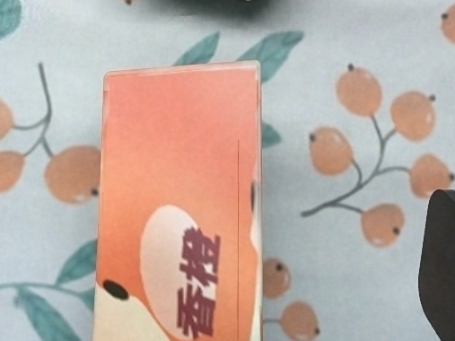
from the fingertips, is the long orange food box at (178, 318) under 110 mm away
Yes.
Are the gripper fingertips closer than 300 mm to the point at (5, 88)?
Yes.
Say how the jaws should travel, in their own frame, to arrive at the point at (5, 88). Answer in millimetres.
Left: 82 mm, down: 14 mm and forward: 159 mm.
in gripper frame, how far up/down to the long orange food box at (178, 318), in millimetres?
Down: 54 mm.
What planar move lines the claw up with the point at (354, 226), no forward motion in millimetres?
Right: 75 mm and down: 70 mm.
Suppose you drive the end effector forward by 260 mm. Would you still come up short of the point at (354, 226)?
No.
